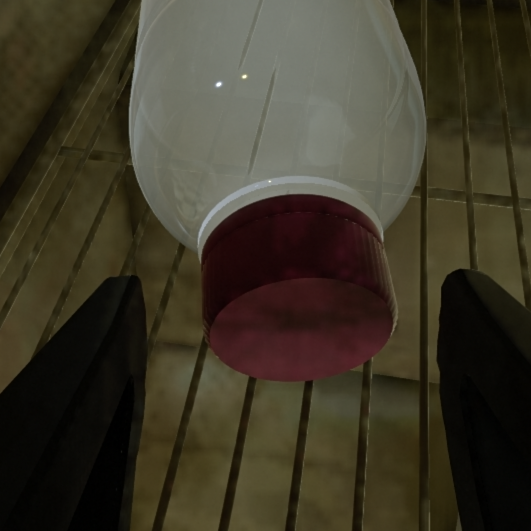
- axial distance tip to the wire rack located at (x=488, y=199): 6.2 cm
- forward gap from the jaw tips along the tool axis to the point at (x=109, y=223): 13.0 cm
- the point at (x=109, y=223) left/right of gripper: left
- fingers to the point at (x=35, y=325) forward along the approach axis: 6.7 cm
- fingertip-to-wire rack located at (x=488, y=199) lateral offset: right by 5.4 cm
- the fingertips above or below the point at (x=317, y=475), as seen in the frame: above
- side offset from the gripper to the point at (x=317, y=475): right by 2.4 cm
